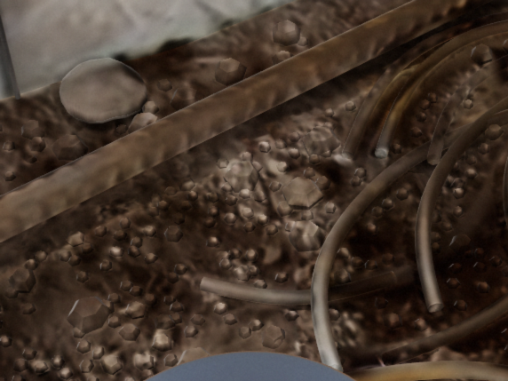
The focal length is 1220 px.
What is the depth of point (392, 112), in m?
0.62
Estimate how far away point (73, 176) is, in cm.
55.5
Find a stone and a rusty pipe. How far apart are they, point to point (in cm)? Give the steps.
Stone: at (94, 80), depth ≈ 62.5 cm
Rusty pipe: at (163, 146), depth ≈ 57.6 cm
Offset in the image plane ≈ 5.6 cm
Depth offset = 62.5 - 57.6 = 4.9 cm
Straight-line distance = √(offset in the image plane² + depth offset²) = √(5.6² + 4.9²) = 7.4 cm
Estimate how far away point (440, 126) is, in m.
0.62
